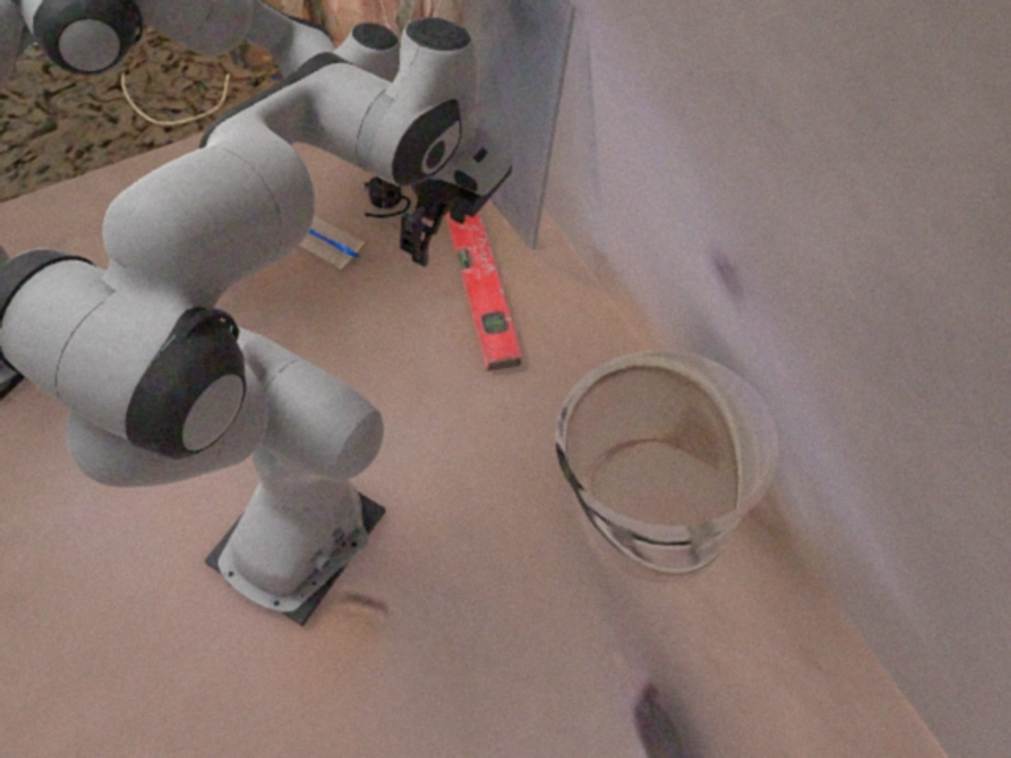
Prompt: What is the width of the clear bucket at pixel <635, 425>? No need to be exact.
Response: About 0.3 m.

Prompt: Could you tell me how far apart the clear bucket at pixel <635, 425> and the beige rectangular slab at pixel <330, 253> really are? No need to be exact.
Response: About 0.6 m.

